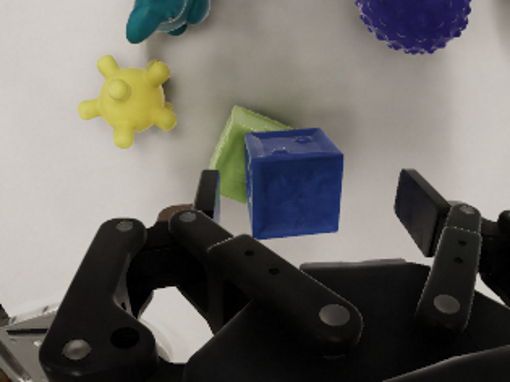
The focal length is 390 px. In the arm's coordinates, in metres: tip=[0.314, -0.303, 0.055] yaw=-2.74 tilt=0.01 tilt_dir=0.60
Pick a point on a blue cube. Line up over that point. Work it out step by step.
Blue cube: at (276, 180)
Where the gripper would land: (277, 101)
Offset right in the picture ~ -0.009 m
Offset up in the picture ~ -0.022 m
Picture right, in the arm's axes = (cos(yaw), sin(yaw)) = (cos(-2.74), sin(-2.74)) = (-0.920, -0.391)
Picture up, in the arm's axes = (-sin(yaw), cos(yaw)) = (0.391, -0.920)
Move = offset right * picture right + offset up * picture up = -0.009 * (-0.920, -0.391) + (-0.022) * (0.391, -0.920) = (0.000, 0.024) m
New position = tip + move = (0.314, -0.303) + (0.000, 0.024) = (0.314, -0.279) m
Distance to move = sqrt(0.000**2 + 0.024**2) = 0.024 m
Lined up before moving (within 0.02 m)? 0.024 >= 0.02, so no
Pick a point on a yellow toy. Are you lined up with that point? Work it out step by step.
Yellow toy: at (144, 107)
Where the gripper would land: (277, 101)
Offset right in the picture ~ -0.097 m
Offset up in the picture ~ 0.007 m
Picture right, in the arm's axes = (cos(yaw), sin(yaw)) = (cos(-2.74), sin(-2.74)) = (-0.920, -0.391)
Picture up, in the arm's axes = (-sin(yaw), cos(yaw)) = (0.391, -0.920)
Move = offset right * picture right + offset up * picture up = -0.097 * (-0.920, -0.391) + 0.007 * (0.391, -0.920) = (0.092, 0.031) m
New position = tip + move = (0.314, -0.303) + (0.092, 0.031) = (0.406, -0.272) m
Distance to move = sqrt(0.092**2 + 0.031**2) = 0.097 m
Lined up (within 0.02 m)? 0.097 >= 0.02, so no
